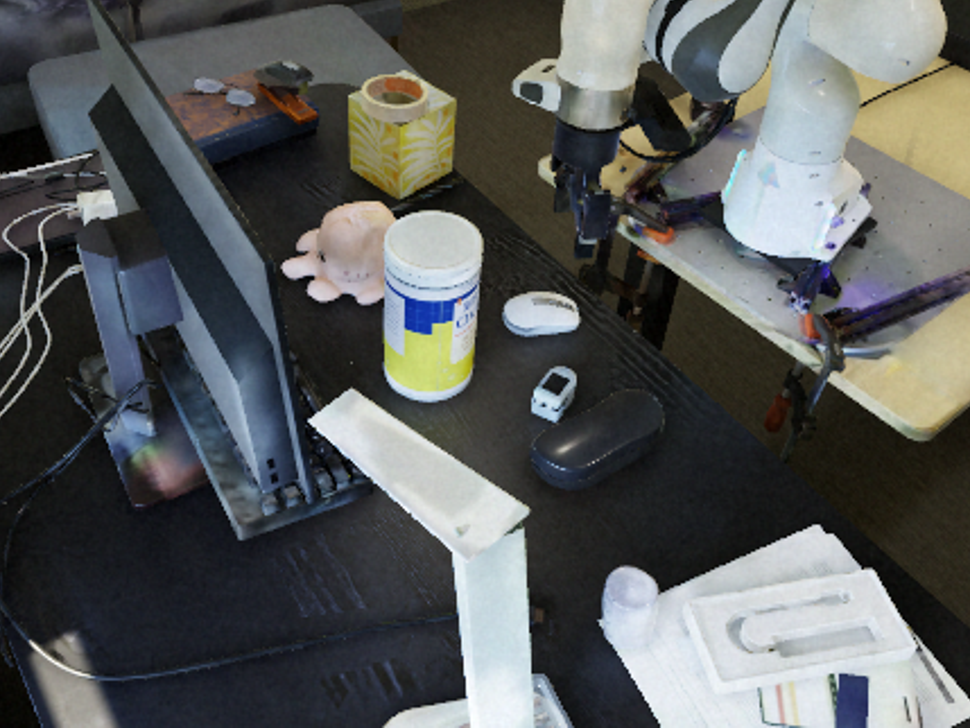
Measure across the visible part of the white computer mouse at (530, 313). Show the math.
Real size ≈ 9.4 cm
Edges: (504, 316), (576, 309)
Apparent size = √((576 - 504)² + (316 - 309)²) = 72 px
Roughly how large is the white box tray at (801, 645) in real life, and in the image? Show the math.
Real size ≈ 21.8 cm
Edges: (683, 651), (897, 610)
Apparent size = √((897 - 683)² + (651 - 610)²) = 218 px
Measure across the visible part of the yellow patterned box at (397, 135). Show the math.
Real size ≈ 15.2 cm
Edges: (351, 135), (454, 135)
Apparent size = 454 - 351 = 103 px
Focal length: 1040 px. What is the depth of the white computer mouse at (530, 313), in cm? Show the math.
Depth = focal length × real size / apparent size = 1040 × 9.4 / 72 = 135.8 cm
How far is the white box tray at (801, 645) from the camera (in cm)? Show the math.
Depth = focal length × real size / apparent size = 1040 × 21.8 / 218 = 104.0 cm
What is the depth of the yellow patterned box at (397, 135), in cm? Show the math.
Depth = focal length × real size / apparent size = 1040 × 15.2 / 103 = 153.5 cm
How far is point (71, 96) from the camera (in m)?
2.24
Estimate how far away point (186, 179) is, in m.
0.97
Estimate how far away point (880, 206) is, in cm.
153.7
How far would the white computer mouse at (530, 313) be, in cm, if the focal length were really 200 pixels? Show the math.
Depth = focal length × real size / apparent size = 200 × 9.4 / 72 = 26.1 cm
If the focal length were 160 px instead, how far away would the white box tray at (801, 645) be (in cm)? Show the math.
Depth = focal length × real size / apparent size = 160 × 21.8 / 218 = 16.0 cm
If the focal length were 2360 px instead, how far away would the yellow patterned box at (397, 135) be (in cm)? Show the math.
Depth = focal length × real size / apparent size = 2360 × 15.2 / 103 = 348.3 cm
